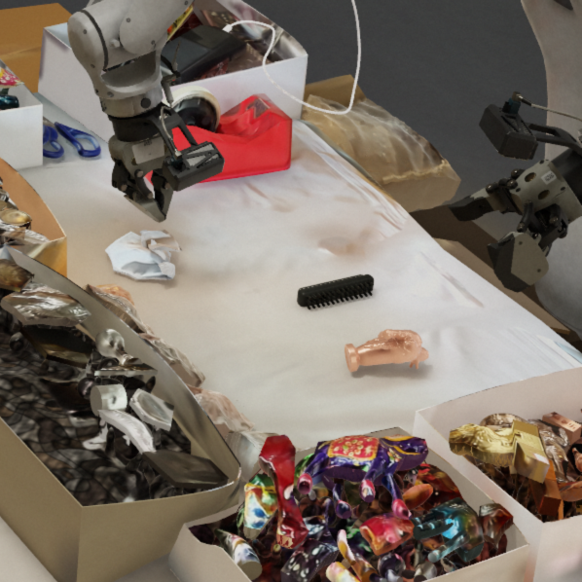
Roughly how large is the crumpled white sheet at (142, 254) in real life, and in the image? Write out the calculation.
Real size ≈ 7.8 cm
Edge pixels: (107, 253), (171, 255)
Size in the image = sqrt((171 - 107)^2 + (255 - 253)^2) = 64 px
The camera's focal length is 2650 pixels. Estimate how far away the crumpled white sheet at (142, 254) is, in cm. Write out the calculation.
Depth = focal length * real size / size in the image = 2650 * 7.8 / 64 = 323.0 cm
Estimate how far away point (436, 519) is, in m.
2.64
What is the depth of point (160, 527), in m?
2.65
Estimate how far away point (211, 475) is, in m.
2.66
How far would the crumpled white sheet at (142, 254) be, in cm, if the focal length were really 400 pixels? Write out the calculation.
Depth = focal length * real size / size in the image = 400 * 7.8 / 64 = 48.8 cm
